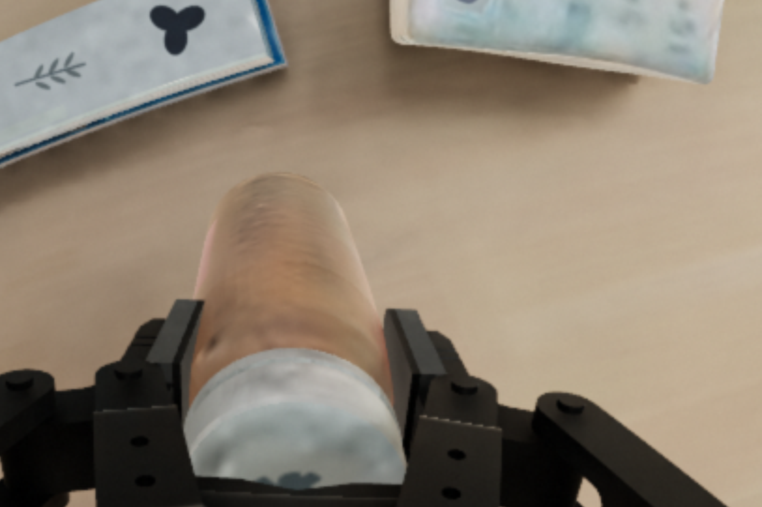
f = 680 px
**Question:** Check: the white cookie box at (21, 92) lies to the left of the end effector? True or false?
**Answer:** true

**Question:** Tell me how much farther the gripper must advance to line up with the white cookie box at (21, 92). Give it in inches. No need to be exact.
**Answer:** 5

